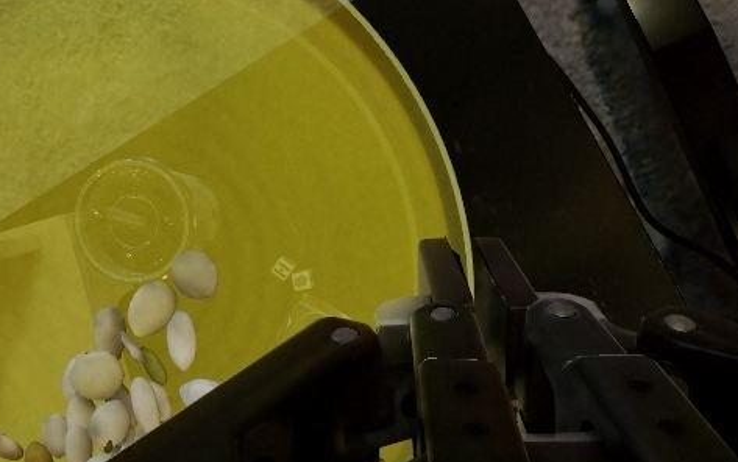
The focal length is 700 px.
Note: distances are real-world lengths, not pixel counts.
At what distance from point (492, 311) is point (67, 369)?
11.8cm

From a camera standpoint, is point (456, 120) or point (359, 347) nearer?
point (359, 347)

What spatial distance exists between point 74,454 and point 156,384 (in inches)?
1.24

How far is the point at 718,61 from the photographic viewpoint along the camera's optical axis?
83.4 cm

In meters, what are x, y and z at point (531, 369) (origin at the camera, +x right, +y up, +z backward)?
(0.029, -0.025, -0.129)

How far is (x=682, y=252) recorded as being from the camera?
99.4 centimetres

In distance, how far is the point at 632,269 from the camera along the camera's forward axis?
0.608 meters

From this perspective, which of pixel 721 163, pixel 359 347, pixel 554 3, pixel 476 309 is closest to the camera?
pixel 359 347

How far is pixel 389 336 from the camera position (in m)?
0.131

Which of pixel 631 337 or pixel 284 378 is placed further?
pixel 631 337

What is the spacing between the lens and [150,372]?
0.612 feet

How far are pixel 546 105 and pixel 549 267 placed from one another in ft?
0.456

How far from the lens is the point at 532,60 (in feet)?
1.987

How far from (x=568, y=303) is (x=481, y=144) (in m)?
0.498

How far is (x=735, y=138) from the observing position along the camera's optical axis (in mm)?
746

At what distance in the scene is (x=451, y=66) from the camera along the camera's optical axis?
24.18 inches

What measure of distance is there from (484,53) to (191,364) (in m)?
0.486

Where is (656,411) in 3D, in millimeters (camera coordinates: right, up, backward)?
(37, -23, -92)

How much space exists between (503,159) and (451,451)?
548 mm

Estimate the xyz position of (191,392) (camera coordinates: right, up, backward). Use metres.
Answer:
(-0.047, -0.043, -0.182)

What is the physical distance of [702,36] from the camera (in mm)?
834

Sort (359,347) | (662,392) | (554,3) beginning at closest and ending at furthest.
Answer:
1. (662,392)
2. (359,347)
3. (554,3)

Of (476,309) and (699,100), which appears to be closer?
(476,309)
